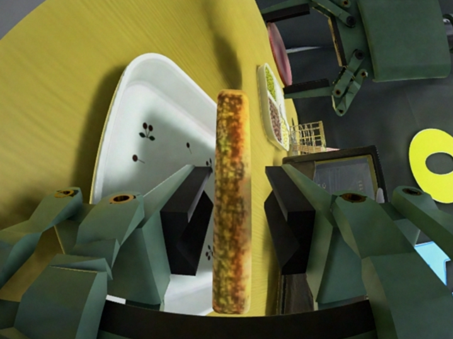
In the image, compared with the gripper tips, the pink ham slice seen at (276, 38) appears higher.
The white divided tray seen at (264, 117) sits 28cm from the gripper's fingertips.
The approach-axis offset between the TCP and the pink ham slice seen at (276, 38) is 15cm.
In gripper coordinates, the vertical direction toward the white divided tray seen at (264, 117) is up.
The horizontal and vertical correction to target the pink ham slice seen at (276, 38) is 4cm to the right and 12cm up.
